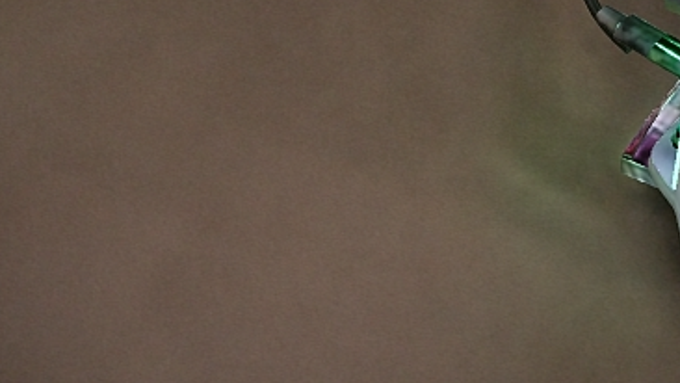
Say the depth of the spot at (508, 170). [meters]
1.95

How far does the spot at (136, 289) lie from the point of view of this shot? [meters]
1.92

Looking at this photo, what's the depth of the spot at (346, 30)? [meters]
2.00

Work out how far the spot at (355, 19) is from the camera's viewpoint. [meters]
2.01

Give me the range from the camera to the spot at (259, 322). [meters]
1.90

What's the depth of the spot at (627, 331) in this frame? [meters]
1.89

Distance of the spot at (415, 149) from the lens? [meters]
1.96

